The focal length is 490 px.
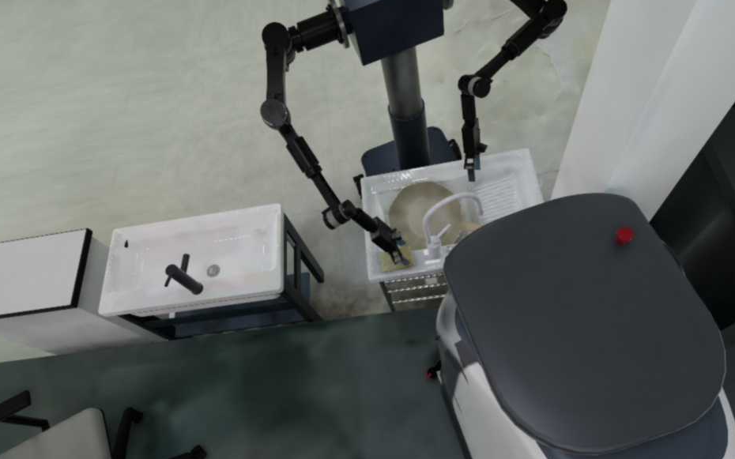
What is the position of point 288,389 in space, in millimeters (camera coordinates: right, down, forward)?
(-358, 725, 2221)

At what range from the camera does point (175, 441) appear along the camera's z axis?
220.5 cm

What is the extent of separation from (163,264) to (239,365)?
0.58 metres

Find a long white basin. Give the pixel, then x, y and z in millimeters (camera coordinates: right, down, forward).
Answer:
(183, 262), at (-706, 128, 1897)

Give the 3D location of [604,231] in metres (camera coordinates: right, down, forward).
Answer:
(0.591, 0.006, 1.227)

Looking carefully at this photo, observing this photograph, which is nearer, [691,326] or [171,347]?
[691,326]

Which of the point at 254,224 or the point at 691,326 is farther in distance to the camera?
the point at 254,224

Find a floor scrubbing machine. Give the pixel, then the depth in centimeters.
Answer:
(529, 331), 114.9 centimeters

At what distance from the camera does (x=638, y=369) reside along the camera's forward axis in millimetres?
1072

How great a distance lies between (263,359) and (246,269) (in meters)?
0.47

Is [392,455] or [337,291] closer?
[392,455]

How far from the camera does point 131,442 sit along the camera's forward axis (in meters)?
2.24

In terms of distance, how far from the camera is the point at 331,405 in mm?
2157

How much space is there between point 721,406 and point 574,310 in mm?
362

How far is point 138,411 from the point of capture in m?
2.27

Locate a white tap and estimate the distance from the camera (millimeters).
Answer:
(435,247), 1776 millimeters

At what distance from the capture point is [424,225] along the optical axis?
1664mm

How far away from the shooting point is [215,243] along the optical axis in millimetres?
2225

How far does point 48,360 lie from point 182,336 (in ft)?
2.30

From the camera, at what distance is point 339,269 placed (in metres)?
2.75
